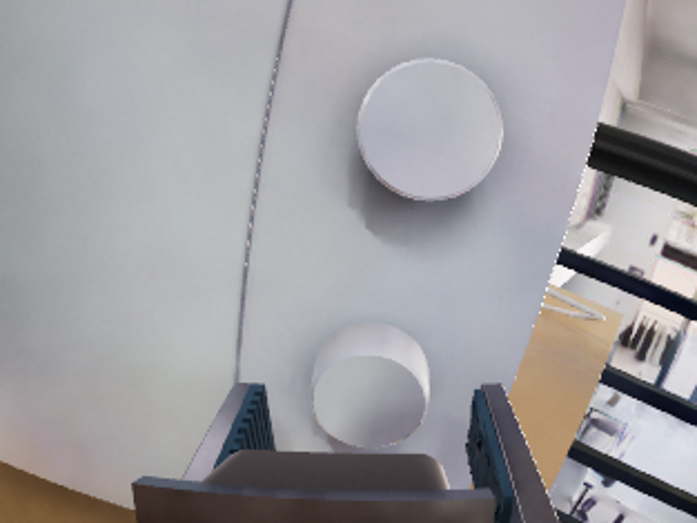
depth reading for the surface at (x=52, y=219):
5.7in
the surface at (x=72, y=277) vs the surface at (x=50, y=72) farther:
the surface at (x=72, y=277)
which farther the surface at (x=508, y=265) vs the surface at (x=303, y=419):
the surface at (x=303, y=419)
